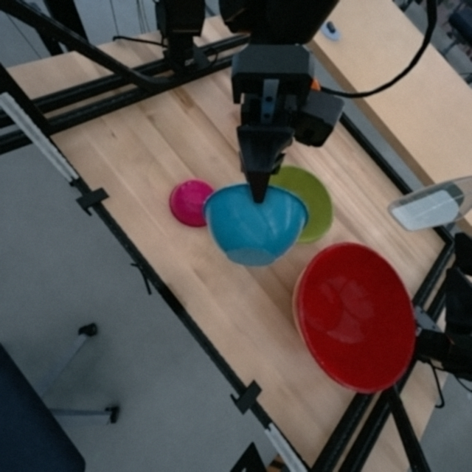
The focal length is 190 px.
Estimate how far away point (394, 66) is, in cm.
73.6
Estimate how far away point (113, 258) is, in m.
1.15
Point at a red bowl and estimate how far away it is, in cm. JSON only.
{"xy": [346, 326], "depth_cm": 44.5}
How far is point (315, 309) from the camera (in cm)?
44.6
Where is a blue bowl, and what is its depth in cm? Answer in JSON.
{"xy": [248, 228], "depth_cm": 22.7}
